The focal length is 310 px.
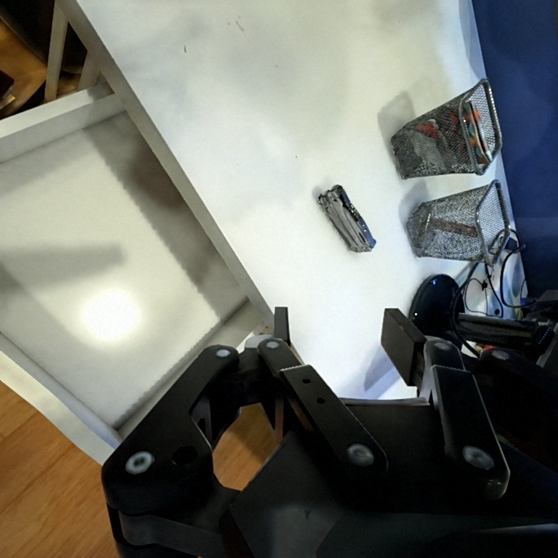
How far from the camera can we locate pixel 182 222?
423 mm

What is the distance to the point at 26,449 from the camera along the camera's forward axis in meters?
0.792

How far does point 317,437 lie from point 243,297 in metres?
0.418

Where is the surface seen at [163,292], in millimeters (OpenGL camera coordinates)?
(-151, -17, -409)

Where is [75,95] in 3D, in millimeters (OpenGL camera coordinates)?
(-185, 167, -286)

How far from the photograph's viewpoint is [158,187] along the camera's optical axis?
1.323 ft

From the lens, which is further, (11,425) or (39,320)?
(11,425)

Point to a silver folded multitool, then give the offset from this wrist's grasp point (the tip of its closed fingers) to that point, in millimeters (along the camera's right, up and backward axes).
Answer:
[358,229], offset (65, 82, -204)

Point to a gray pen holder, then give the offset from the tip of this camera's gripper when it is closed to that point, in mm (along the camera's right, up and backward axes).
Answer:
[412,229], offset (186, 104, -339)

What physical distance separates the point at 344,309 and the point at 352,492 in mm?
355

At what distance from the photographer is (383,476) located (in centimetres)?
6.5

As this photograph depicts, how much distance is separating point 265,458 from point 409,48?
1356 millimetres

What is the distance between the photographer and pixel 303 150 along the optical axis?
0.360 m

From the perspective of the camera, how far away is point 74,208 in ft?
1.137

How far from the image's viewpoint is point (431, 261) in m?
0.558

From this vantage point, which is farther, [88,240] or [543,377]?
[88,240]

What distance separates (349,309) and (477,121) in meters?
0.268

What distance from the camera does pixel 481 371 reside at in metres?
0.114
